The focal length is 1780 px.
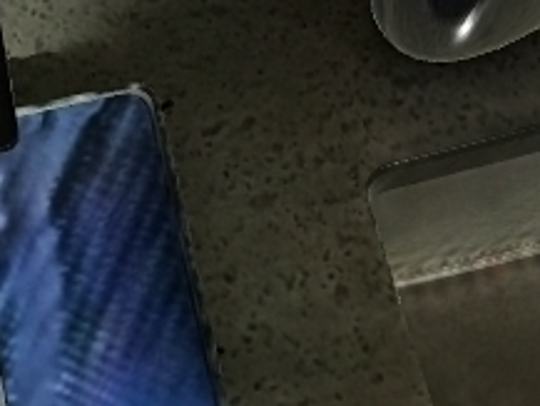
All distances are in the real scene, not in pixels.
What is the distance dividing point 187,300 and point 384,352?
0.107 metres

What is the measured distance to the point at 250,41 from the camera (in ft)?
2.497

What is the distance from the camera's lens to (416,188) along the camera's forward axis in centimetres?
79.2

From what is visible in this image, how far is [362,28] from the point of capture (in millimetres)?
762

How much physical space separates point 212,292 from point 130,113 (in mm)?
91

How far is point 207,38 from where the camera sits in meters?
0.762

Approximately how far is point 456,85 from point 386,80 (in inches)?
1.13

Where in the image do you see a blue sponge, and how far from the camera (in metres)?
(85, 404), 0.613 metres

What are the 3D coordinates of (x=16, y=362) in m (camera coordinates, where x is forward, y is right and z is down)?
(0.621, -0.089, 0.056)

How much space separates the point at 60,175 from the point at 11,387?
0.274 ft

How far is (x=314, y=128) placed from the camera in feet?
2.440

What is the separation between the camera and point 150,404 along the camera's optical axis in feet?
2.010

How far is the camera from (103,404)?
61.3 cm

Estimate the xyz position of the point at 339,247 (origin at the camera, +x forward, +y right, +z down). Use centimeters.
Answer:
(72.2, 2.8, 1.8)

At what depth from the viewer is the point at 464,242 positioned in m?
0.867
